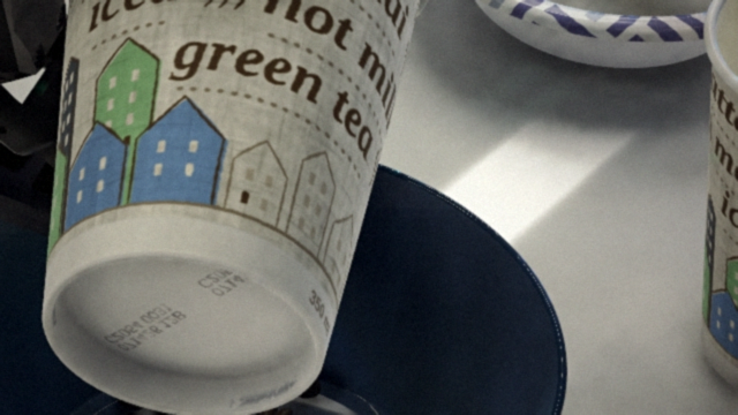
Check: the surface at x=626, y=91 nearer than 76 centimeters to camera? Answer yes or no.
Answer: No
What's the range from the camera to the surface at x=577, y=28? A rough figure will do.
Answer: 93 centimeters
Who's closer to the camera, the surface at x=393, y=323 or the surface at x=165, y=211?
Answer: The surface at x=165, y=211
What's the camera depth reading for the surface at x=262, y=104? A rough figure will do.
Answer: 59 centimeters
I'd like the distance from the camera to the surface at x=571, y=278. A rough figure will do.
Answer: 89 centimeters
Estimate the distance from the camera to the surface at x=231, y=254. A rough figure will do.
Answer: 58 centimeters
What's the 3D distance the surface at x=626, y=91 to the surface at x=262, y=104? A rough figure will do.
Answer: 38 centimeters
